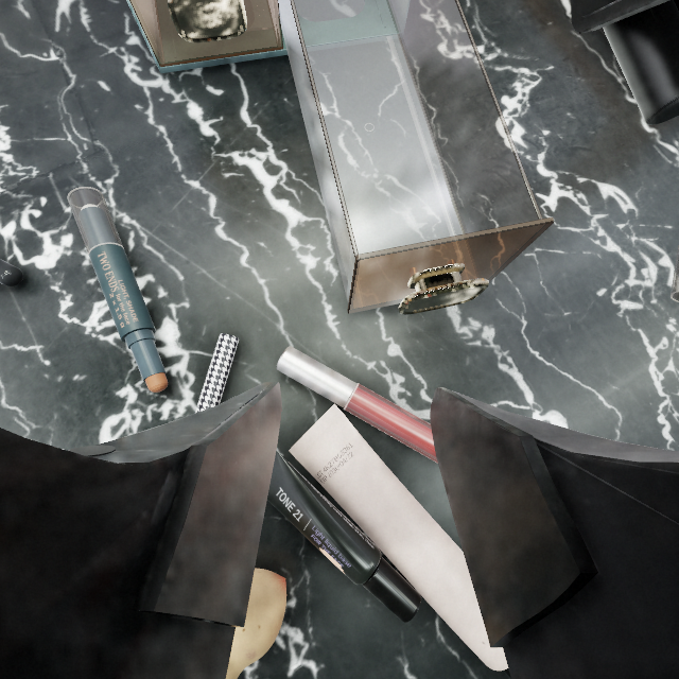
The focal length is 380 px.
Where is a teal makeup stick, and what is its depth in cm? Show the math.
Position in the image: (121, 280)
Edge pixels: (103, 245), (160, 391)
Size in pixels = √((160 − 103)² + (391 − 245)²) = 157 px
Physical size ≈ 8.2 cm
Depth = focal length × physical size ÷ size in pixels = 380 × 8.2 ÷ 157 = 19.8 cm
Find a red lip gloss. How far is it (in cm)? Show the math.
Position in the image: (385, 416)
Edge pixels: (390, 435), (405, 409)
Size in pixels = √((405 − 390)² + (435 − 409)²) = 30 px
Physical size ≈ 1.5 cm
Depth = focal length × physical size ÷ size in pixels = 380 × 1.5 ÷ 30 = 19.0 cm
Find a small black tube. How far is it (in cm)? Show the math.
Position in the image: (321, 516)
Edge pixels: (303, 534), (331, 504)
Size in pixels = √((331 − 303)² + (534 − 504)²) = 41 px
Physical size ≈ 1.9 cm
Depth = focal length × physical size ÷ size in pixels = 380 × 1.9 ÷ 41 = 17.6 cm
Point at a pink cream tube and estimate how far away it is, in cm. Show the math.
Position in the image: (447, 578)
Edge pixels: (392, 562), (435, 522)
Size in pixels = √((435 − 392)² + (562 − 522)²) = 59 px
Physical size ≈ 2.6 cm
Depth = focal length × physical size ÷ size in pixels = 380 × 2.6 ÷ 59 = 16.7 cm
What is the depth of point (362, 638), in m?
0.17
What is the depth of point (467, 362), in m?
0.21
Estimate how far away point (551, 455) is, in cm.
6.5
